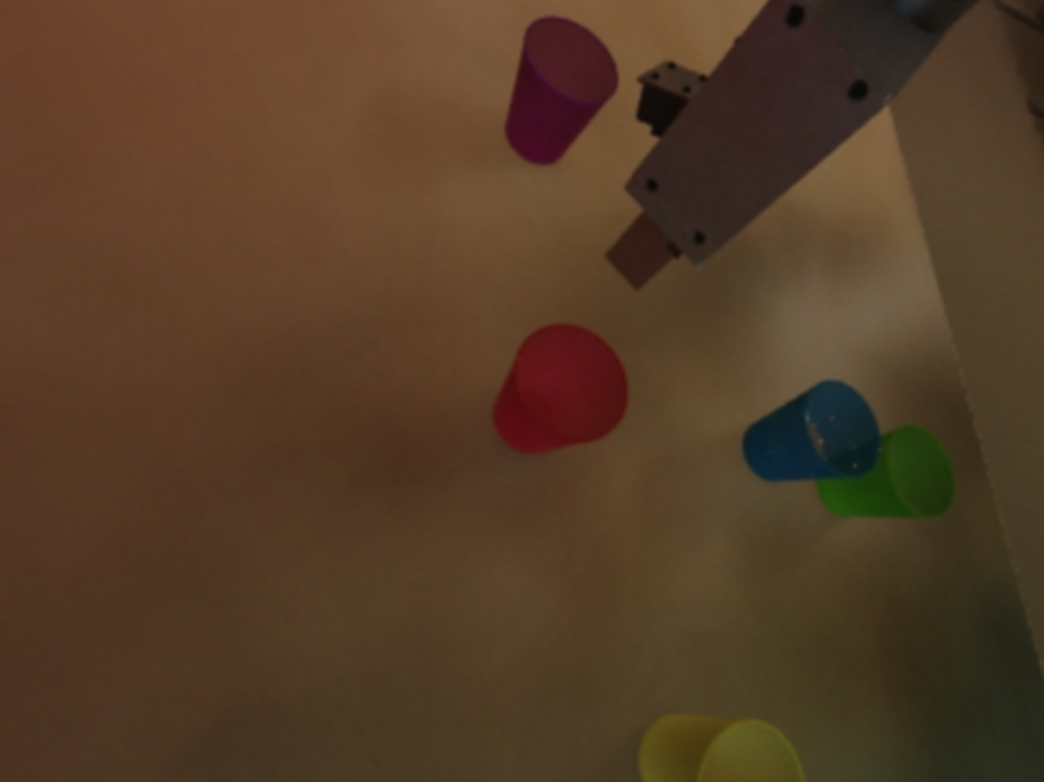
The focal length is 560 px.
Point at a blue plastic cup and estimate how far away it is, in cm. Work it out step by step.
Position in the image: (832, 413)
Endpoints: (808, 389), (813, 480)
Apparent size = sqrt((813 - 808)^2 + (480 - 389)^2) = 91 px
Actual size ≈ 6.9 cm
Depth = focal length * actual size / apparent size = 560 * 6.9 / 91 = 42.5 cm
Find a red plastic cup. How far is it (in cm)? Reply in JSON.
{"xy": [571, 375], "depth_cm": 38.7}
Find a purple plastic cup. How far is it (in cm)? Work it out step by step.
Position in the image: (562, 82)
Endpoints: (514, 83), (604, 103)
Apparent size = sqrt((604 - 514)^2 + (103 - 83)^2) = 92 px
Actual size ≈ 6.9 cm
Depth = focal length * actual size / apparent size = 560 * 6.9 / 92 = 42.0 cm
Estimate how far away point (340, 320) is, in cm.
37.2
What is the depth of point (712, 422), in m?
0.470
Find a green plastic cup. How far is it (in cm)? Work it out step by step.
Position in the image: (902, 474)
Endpoints: (885, 433), (885, 516)
Apparent size = 516 - 433 = 83 px
Actual size ≈ 6.6 cm
Depth = focal length * actual size / apparent size = 560 * 6.6 / 83 = 44.5 cm
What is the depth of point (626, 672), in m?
0.383
